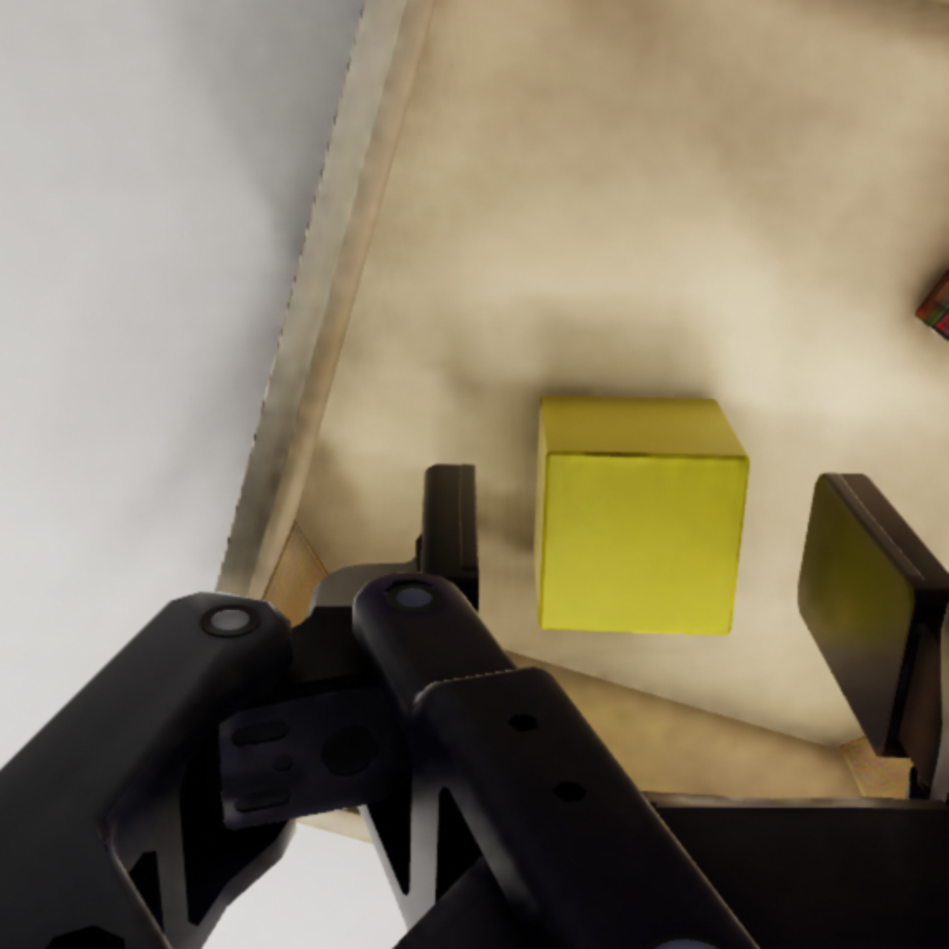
Prompt: Looking through the gripper camera, what's the vertical distance between the gripper's aim line and the surface at [107, 406]?
Response: 0.002 m up

Prompt: Looking through the gripper camera, what's the vertical distance between the gripper's aim line and the surface at [584, 639]?
Response: 0.039 m down

Prompt: how far is the surface at [584, 639] off the gripper centerline, left or right?
Response: 0.002 m to the left

Prompt: Is the surface at [107, 406] right of the gripper or left of it?
Response: left

Prompt: How far forward is the surface at [107, 406], measured from the fingertips along where the gripper points?
Response: 0.041 m

